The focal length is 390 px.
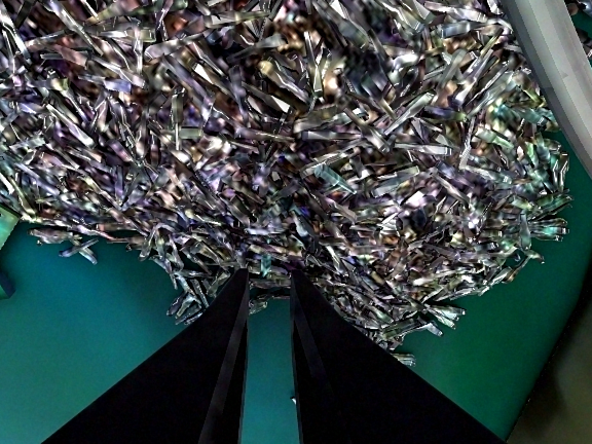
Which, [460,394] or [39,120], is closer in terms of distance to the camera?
[39,120]

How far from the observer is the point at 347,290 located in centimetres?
13.0

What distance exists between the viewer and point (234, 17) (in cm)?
8.1

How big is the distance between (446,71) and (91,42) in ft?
0.262

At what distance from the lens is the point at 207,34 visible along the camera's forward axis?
0.086 metres

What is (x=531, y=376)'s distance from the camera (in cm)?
17.0

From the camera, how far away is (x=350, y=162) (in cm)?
9.6

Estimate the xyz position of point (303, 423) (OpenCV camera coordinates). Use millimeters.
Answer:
(2, 47, 92)

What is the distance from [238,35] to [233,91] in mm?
12

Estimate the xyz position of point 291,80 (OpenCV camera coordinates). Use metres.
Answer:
(-0.001, -0.032, 0.089)

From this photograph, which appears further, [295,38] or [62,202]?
[62,202]

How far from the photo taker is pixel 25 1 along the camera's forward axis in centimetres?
8.4

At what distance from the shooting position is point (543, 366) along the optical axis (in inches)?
6.55

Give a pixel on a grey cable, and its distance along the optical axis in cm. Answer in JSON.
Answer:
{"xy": [576, 109], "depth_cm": 6.2}

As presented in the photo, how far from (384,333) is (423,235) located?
0.050 meters

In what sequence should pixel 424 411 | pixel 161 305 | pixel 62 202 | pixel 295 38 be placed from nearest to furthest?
pixel 424 411 → pixel 295 38 → pixel 62 202 → pixel 161 305

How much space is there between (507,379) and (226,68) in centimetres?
16.6

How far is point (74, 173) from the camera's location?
106 millimetres
